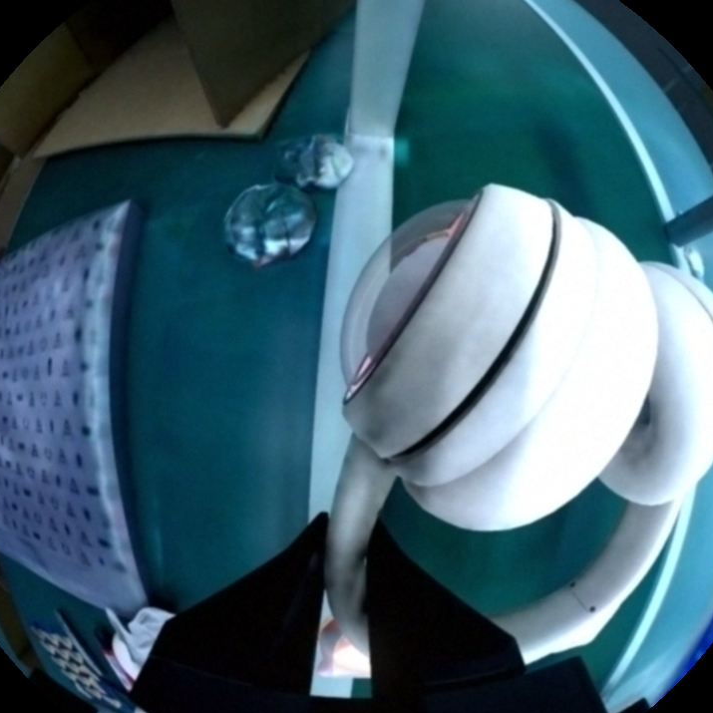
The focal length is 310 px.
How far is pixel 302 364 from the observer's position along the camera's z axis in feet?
0.59

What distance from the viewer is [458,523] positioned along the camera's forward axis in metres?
0.06

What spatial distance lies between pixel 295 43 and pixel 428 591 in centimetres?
37.9

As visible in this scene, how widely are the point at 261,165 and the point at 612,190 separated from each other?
366 mm

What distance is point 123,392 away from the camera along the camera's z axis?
165mm

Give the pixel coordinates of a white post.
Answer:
(392, 34)

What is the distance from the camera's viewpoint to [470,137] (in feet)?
0.73

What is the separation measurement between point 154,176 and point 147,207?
3.4 cm

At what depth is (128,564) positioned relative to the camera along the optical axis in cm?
13.6

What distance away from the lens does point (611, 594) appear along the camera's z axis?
0.08 m

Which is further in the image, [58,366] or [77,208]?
[77,208]

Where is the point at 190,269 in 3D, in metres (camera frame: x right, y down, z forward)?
(-0.110, -0.058, 0.182)

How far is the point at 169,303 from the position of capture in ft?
0.58

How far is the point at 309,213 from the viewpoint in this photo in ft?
0.61

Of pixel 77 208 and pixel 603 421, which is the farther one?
pixel 77 208

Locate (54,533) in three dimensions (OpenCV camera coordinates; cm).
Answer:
(-23.7, 13.5, 13.1)

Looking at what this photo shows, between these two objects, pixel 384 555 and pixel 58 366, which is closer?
pixel 384 555

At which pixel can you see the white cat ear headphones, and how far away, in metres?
[482,373], 0.046 metres

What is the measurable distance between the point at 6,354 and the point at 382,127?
371 millimetres
